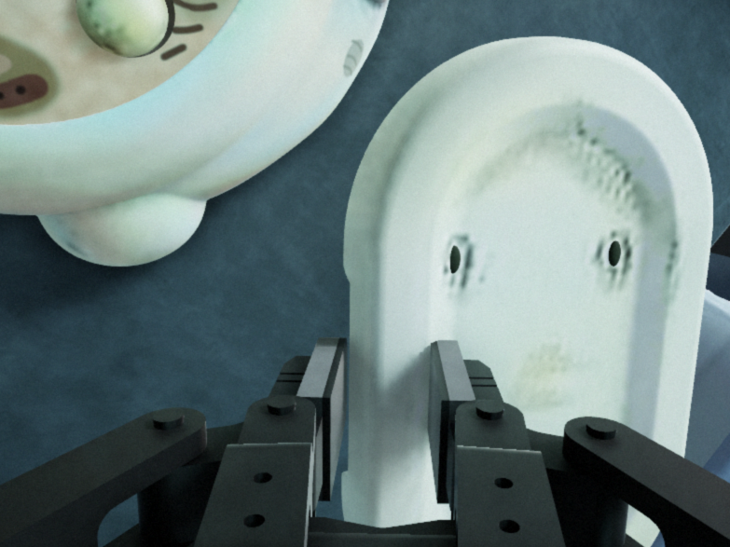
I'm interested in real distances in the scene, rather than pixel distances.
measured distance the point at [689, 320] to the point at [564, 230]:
4.9 cm
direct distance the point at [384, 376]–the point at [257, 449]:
6.0 cm
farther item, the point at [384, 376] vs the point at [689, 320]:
the point at [689, 320]
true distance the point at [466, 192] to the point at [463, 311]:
3.0 cm
